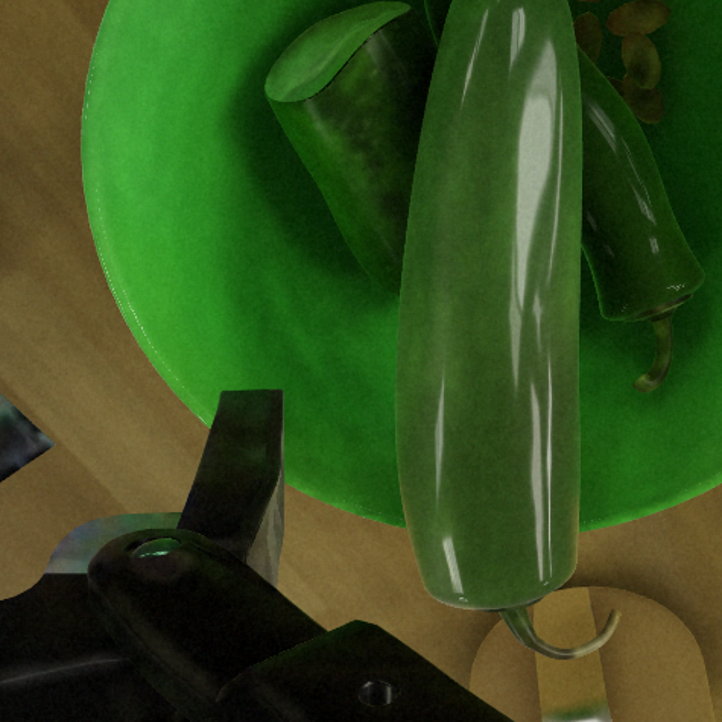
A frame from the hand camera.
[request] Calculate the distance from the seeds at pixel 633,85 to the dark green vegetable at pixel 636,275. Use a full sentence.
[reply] In the real scene, the seeds at pixel 633,85 and the dark green vegetable at pixel 636,275 are separated by 4.9 centimeters, point to point.
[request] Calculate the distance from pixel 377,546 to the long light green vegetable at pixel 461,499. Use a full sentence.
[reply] In the real scene, pixel 377,546 and the long light green vegetable at pixel 461,499 are separated by 13.3 centimeters, point to point.
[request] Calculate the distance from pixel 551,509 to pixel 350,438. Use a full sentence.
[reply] In the real scene, pixel 551,509 and pixel 350,438 are separated by 5.7 centimeters, point to point.
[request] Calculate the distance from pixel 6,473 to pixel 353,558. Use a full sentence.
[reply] In the real scene, pixel 6,473 and pixel 353,558 are separated by 10.0 centimeters, point to point.
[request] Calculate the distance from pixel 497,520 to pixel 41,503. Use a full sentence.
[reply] In the real scene, pixel 497,520 and pixel 41,503 are separated by 17.2 centimeters, point to point.
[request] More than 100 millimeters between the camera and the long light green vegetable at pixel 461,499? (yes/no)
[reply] Yes.
